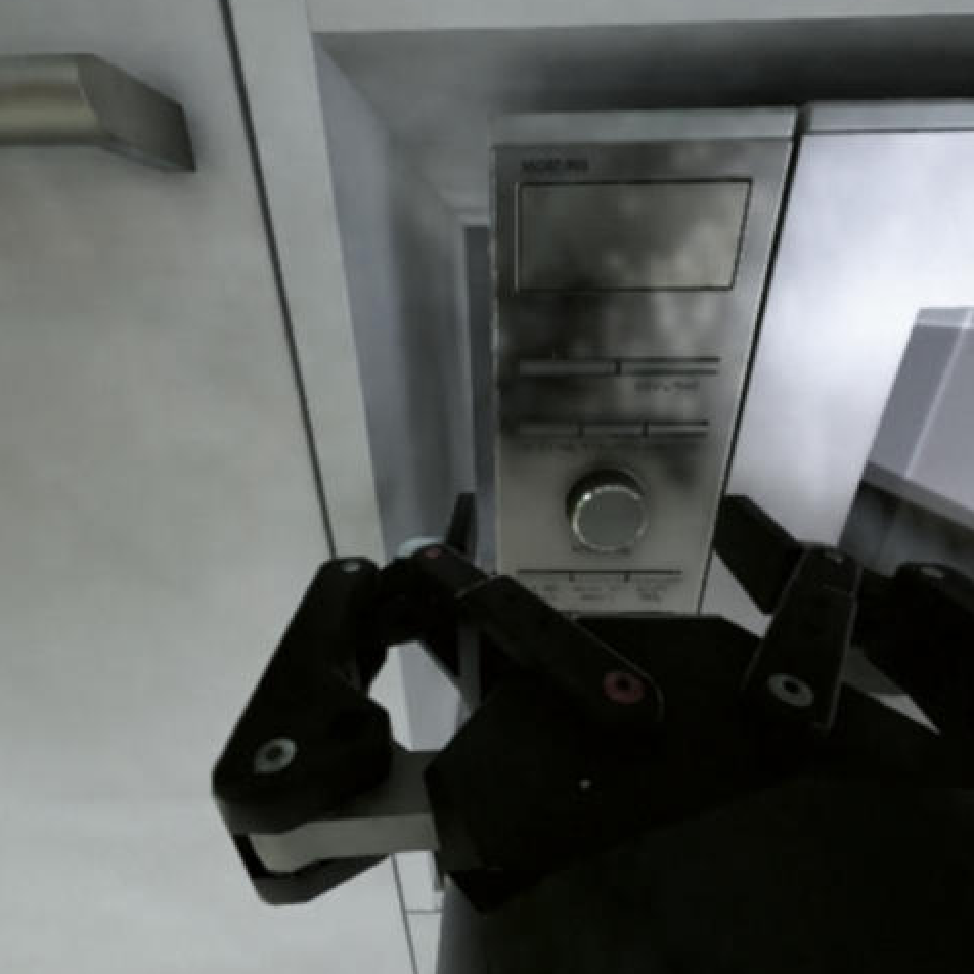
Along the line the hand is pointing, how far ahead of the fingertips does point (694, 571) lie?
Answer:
Around 0.009m
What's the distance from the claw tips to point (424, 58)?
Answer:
Around 0.138m
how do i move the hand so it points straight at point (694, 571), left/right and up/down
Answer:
Right: 0.047m; down: 0.035m
